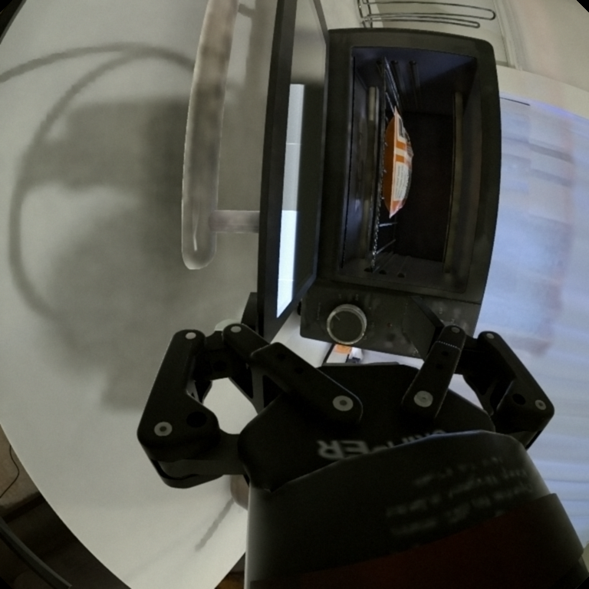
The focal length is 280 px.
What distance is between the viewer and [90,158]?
0.09 m

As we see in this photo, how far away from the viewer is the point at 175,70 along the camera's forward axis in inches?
4.49

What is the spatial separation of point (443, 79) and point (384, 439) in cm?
38.1

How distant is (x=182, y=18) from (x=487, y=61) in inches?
10.97

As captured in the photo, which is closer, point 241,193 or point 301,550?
point 301,550

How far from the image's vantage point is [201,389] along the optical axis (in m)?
0.11

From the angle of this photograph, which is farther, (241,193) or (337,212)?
(337,212)

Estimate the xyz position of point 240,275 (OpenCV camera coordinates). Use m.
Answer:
(-0.043, -0.015, 0.219)

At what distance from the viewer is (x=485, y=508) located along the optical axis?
0.03m

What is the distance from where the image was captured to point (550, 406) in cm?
6.6

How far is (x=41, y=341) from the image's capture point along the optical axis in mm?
87

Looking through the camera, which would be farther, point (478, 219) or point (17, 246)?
point (478, 219)

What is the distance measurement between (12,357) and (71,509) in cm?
10.1

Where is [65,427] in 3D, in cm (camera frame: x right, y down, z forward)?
(-11.5, 6.7, 9.7)

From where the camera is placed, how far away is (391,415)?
0.248ft

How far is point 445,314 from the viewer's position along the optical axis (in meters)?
0.26

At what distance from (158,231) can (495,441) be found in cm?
16.4
